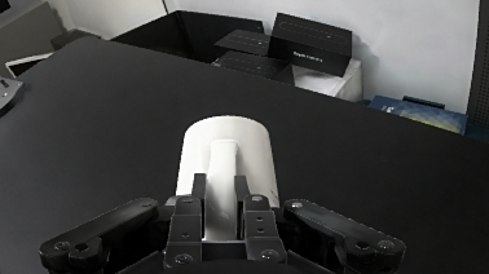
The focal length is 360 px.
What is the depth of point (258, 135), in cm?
26.6
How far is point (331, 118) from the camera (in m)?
0.459
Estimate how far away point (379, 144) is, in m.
0.398
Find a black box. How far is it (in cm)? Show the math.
Location: (304, 42)
Opposite edges: (271, 34), (351, 55)
Size in pixels = √((351 − 271)² + (55 − 34)²) = 83 px
Actual size ≈ 19.7 cm
Depth = focal length × actual size / size in pixels = 360 × 19.7 / 83 = 85.4 cm
